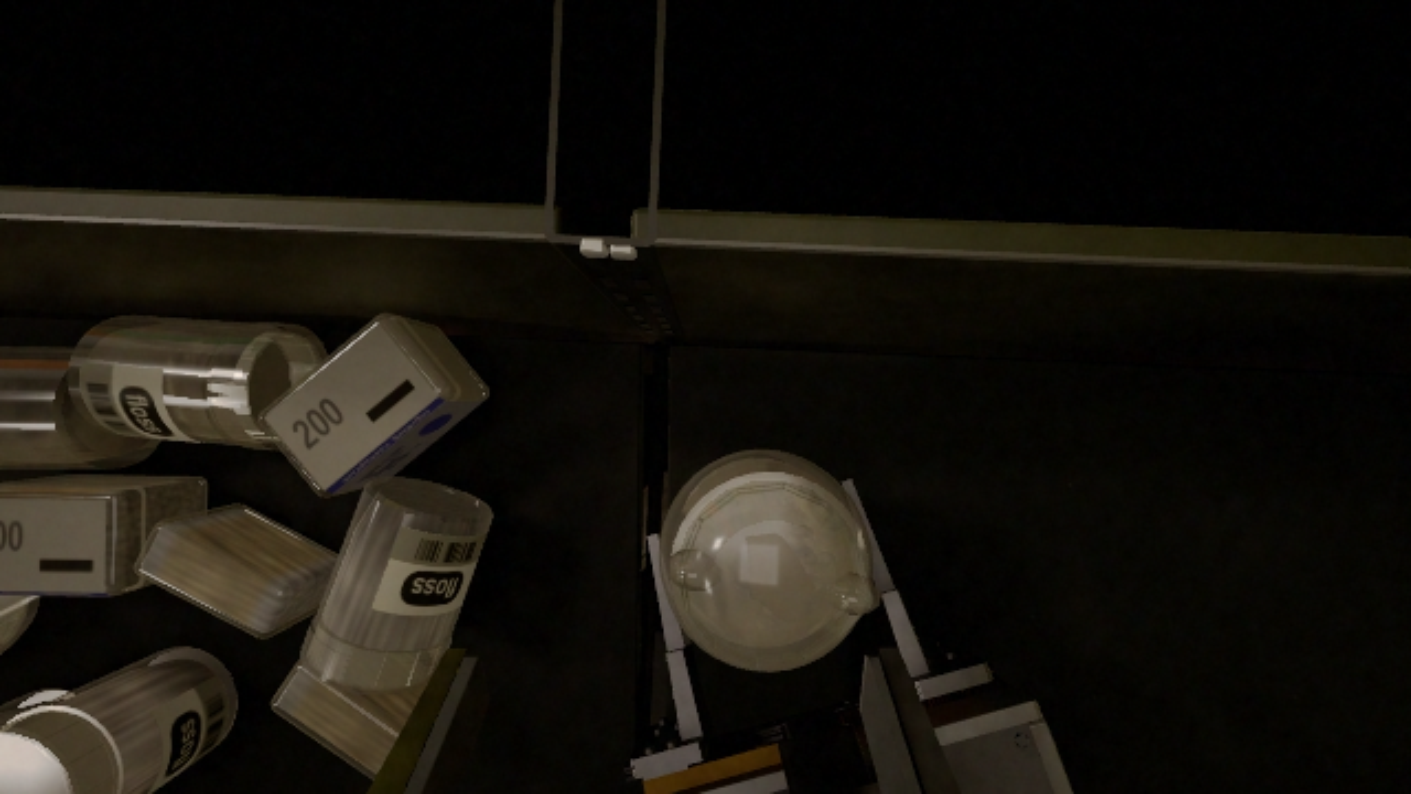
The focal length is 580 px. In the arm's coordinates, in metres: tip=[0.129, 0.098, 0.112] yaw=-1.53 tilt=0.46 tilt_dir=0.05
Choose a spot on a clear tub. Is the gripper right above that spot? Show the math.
Clear tub: at (122, 353)
Spot straight below the gripper: (684, 591)
Error right in the image ≈ -0.256 m
Error up in the image ≈ 0.080 m
Image right, in the arm's axes = (cos(yaw), sin(yaw)) = (cos(-1.53), sin(-1.53)) = (0.041, -0.999)
Image up, in the arm's axes = (-sin(yaw), cos(yaw)) = (0.999, 0.041)
Move = error right · image right + error up · image up = -0.256 · (0.041, -0.999) + 0.080 · (0.999, 0.041) = (0.069, 0.259) m
Target = tip + move = (0.129, 0.098) + (0.069, 0.259) = (0.198, 0.357) m
Distance to move = √(0.069² + 0.259²) = 0.268 m
Lined up (within 0.02 m)? 0.268 ≥ 0.02, so no
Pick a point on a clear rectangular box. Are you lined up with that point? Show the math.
Clear rectangular box: at (261, 592)
Spot straight below the gripper: (684, 591)
Error right in the image ≈ -0.196 m
Error up in the image ≈ -0.029 m
Image right, in the arm's axes = (cos(yaw), sin(yaw)) = (cos(-1.53), sin(-1.53)) = (0.041, -0.999)
Image up, in the arm's axes = (-sin(yaw), cos(yaw)) = (0.999, 0.041)
Move = error right · image right + error up · image up = -0.196 · (0.041, -0.999) + (-0.029) · (0.999, 0.041) = (-0.037, 0.195) m
Target = tip + move = (0.129, 0.098) + (-0.037, 0.195) = (0.092, 0.293) m
Distance to move = √((-0.037)² + 0.195²) = 0.198 m
Lined up (within 0.02 m)? 0.198 ≥ 0.02, so no
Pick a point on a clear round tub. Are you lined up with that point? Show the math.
Clear round tub: at (397, 601)
Spot straight below the gripper: (684, 591)
Error right in the image ≈ -0.129 m
Error up in the image ≈ -0.030 m
Image right, in the arm's axes = (cos(yaw), sin(yaw)) = (cos(-1.53), sin(-1.53)) = (0.041, -0.999)
Image up, in the arm's axes = (-sin(yaw), cos(yaw)) = (0.999, 0.041)
Move = error right · image right + error up · image up = -0.129 · (0.041, -0.999) + (-0.030) · (0.999, 0.041) = (-0.035, 0.128) m
Target = tip + move = (0.129, 0.098) + (-0.035, 0.128) = (0.094, 0.226) m
Distance to move = √((-0.035)² + 0.128²) = 0.133 m
Lined up (within 0.02 m)? 0.133 ≥ 0.02, so no
